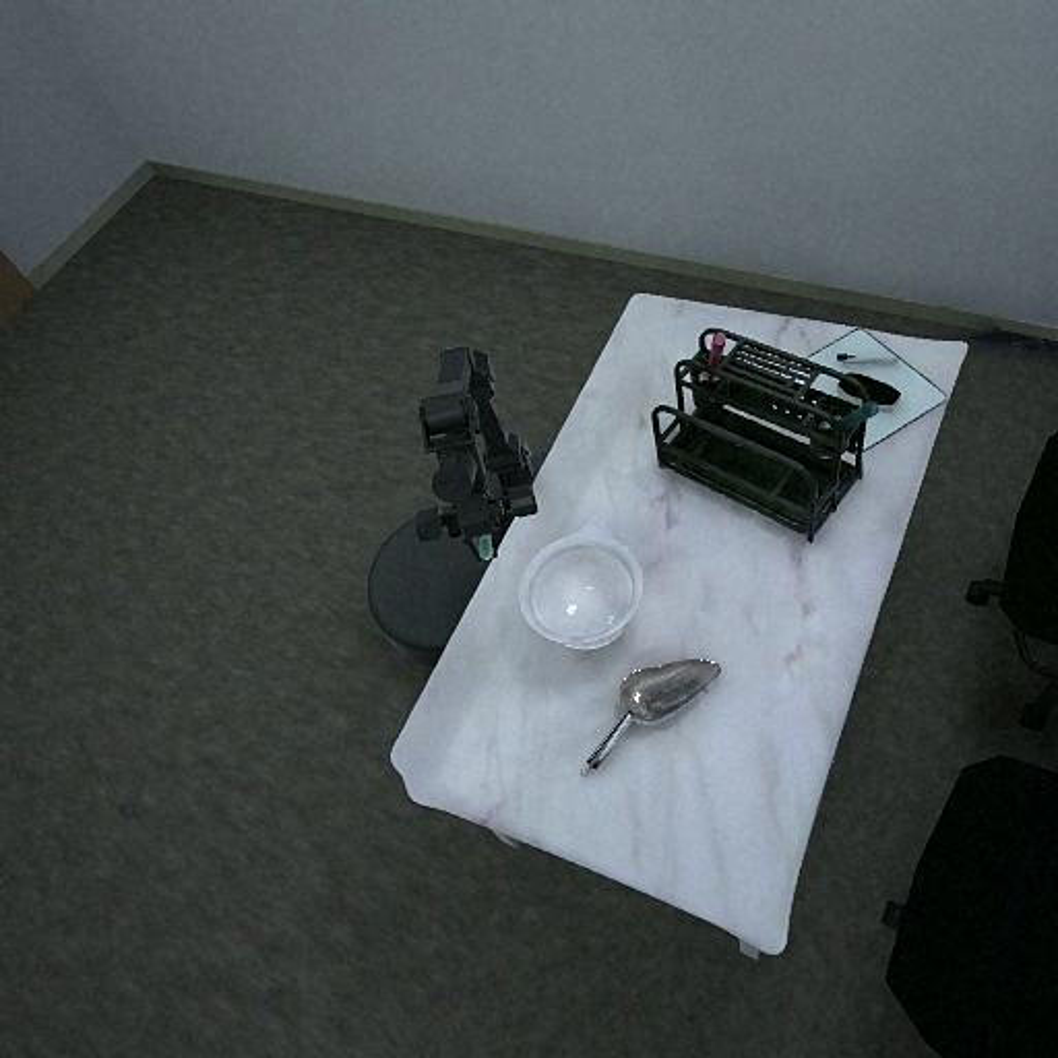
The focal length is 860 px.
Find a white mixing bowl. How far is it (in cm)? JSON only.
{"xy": [598, 600], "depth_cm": 160.8}
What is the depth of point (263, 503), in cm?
288.9
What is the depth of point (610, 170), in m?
2.83
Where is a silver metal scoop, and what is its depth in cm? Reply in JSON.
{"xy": [647, 693], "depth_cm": 149.9}
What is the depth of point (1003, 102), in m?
2.08
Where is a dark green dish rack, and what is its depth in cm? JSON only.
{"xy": [759, 478], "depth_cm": 167.6}
